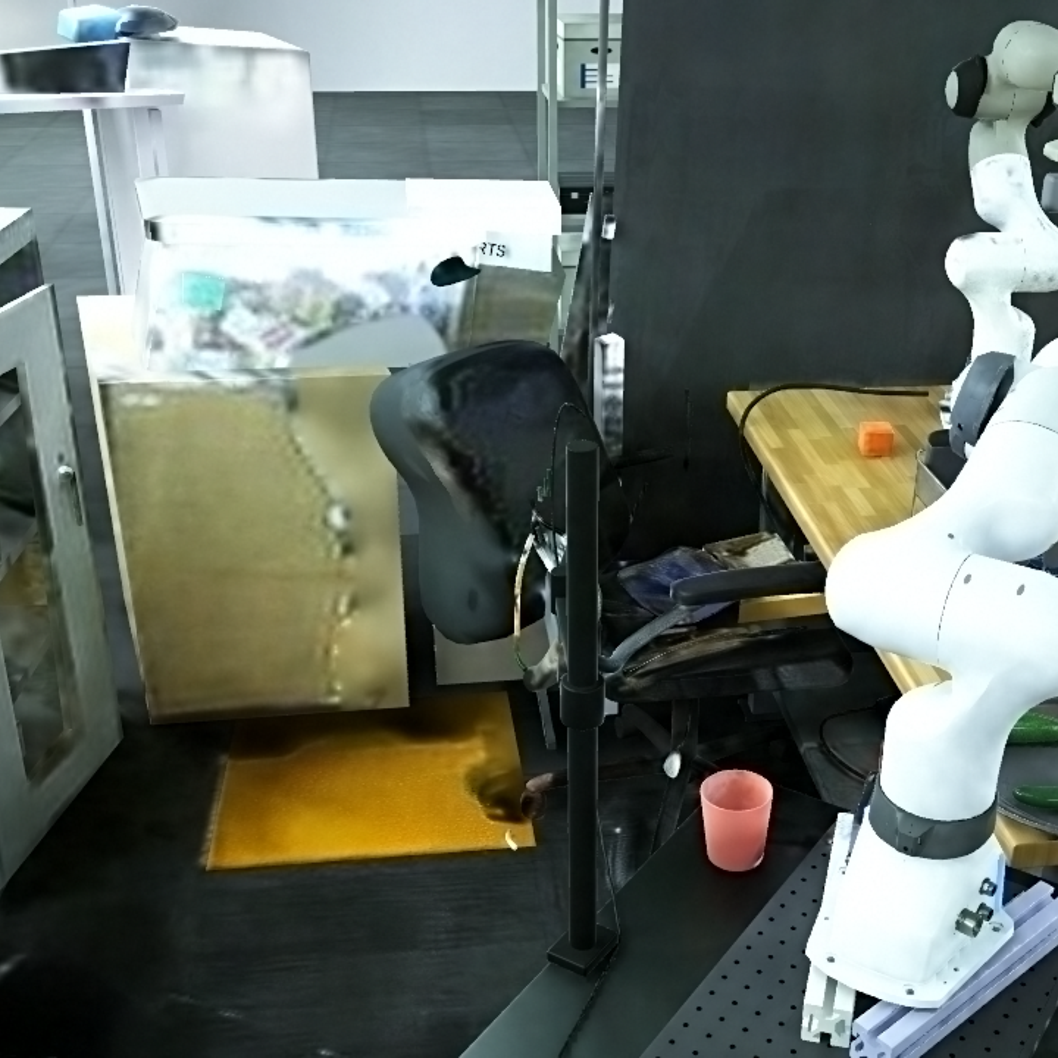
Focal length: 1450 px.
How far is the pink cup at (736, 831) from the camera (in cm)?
157.8
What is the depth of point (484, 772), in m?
3.061
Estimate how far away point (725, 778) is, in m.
1.630
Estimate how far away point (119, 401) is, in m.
2.872
